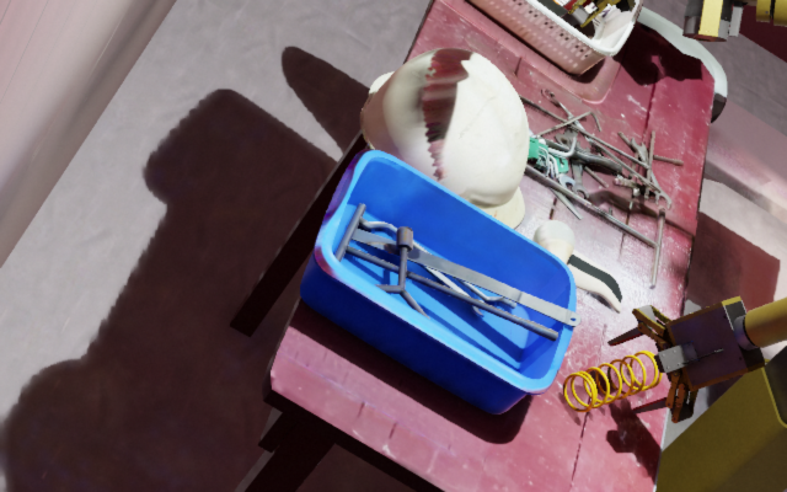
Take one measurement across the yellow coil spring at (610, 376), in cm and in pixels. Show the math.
Real size ~ 5.0 cm
Edge pixels: (606, 363), (618, 399)
Size in pixels = sqrt((618 - 606)**2 + (399 - 363)**2) = 38 px
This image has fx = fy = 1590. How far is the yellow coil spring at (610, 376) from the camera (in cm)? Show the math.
Depth = focal length * real size / size in pixels = 1590 * 5.0 / 38 = 209.2 cm
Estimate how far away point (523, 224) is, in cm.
223.7
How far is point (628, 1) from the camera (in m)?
2.502
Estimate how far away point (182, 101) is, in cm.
363.2
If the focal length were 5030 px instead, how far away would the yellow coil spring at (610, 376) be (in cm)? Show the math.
Depth = focal length * real size / size in pixels = 5030 * 5.0 / 38 = 661.8 cm
